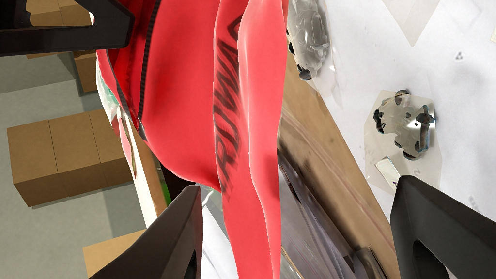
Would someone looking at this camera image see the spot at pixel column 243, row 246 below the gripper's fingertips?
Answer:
Yes.
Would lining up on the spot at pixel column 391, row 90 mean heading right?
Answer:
yes
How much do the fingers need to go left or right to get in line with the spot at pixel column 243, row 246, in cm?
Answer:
To line the gripper up with the spot at pixel column 243, row 246, it needs to move 1.3 cm left.
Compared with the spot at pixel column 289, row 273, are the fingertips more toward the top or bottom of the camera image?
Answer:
The fingertips are closer to the top edge than the spot at pixel column 289, row 273.
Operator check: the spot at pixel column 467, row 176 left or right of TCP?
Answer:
To bring the tool in line with the spot at pixel column 467, row 176, nudge it right.
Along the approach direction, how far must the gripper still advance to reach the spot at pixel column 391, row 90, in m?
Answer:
Moving straight along its axis, the tool tip reaches the level of the spot at pixel column 391, row 90 after 0.189 m.
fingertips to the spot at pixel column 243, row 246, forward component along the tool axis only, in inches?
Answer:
Moving straight along its axis, the tool tip reaches the level of the spot at pixel column 243, row 246 after 0.9 in.
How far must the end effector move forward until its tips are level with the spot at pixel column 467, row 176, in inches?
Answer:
The along-axis distance from the fingertips to the spot at pixel column 467, row 176 works out to 4.7 in.
